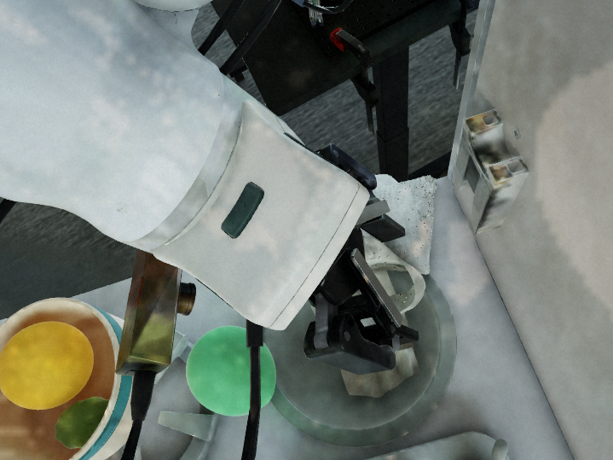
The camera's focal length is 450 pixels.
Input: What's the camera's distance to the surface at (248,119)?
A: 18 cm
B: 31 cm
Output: A
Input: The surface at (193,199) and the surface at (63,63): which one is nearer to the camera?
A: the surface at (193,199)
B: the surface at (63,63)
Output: B
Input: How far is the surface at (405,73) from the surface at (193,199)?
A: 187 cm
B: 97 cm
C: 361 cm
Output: B
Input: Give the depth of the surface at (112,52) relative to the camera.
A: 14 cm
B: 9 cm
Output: A
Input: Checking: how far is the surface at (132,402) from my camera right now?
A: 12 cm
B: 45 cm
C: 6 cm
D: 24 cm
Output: D
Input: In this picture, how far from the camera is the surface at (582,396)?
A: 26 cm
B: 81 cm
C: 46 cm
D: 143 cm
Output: A
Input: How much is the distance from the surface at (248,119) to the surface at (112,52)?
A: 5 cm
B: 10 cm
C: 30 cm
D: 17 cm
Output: A
